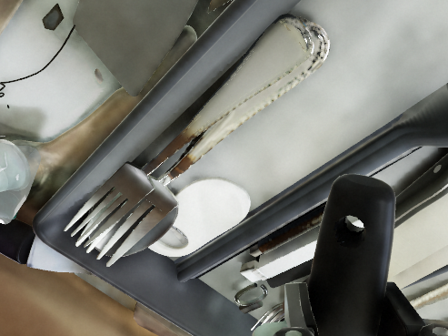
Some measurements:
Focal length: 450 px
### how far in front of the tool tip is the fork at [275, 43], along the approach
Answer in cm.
9.0

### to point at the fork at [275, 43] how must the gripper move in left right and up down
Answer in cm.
2.1 left / 10.3 up

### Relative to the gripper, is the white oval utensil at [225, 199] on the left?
yep

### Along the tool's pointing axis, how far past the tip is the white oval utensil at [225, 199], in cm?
15.6

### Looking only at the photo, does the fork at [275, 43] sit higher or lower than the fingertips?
higher

